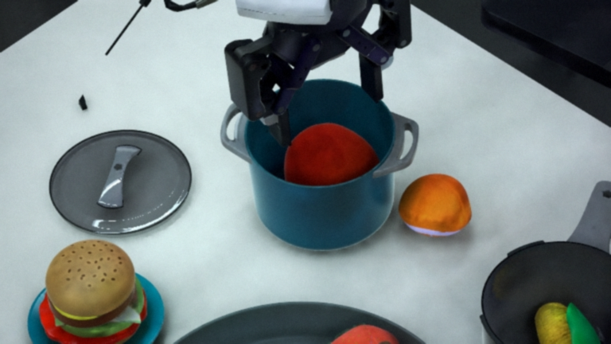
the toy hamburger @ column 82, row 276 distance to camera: 6 feet
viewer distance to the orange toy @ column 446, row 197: 6 feet
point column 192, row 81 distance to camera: 6 feet
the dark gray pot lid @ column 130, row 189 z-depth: 6 feet
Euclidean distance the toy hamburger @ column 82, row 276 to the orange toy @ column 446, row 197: 1 foot
